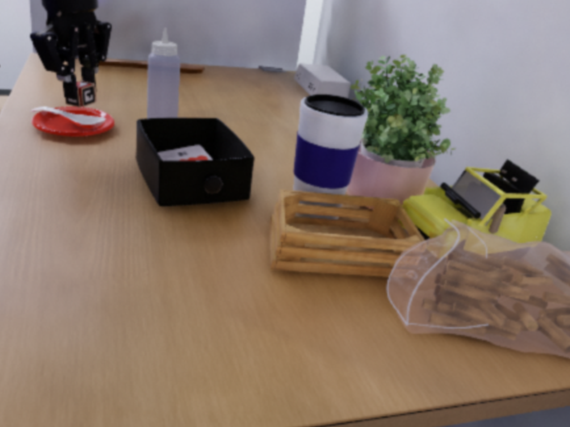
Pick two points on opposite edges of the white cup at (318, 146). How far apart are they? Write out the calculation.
Physical size ≈ 8.1 cm
Edges: (295, 143), (356, 153)
Size in the image = √((356 - 295)² + (153 - 143)²) = 62 px
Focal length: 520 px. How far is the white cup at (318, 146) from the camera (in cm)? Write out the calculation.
Distance from the camera = focal length · physical size / size in the image = 520 · 8.1 / 62 = 67.9 cm
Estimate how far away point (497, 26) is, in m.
0.824
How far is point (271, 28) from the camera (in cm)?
145.1
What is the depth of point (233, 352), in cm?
48.4
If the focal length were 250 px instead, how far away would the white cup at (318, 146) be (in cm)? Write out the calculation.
Distance from the camera = focal length · physical size / size in the image = 250 · 8.1 / 62 = 32.7 cm
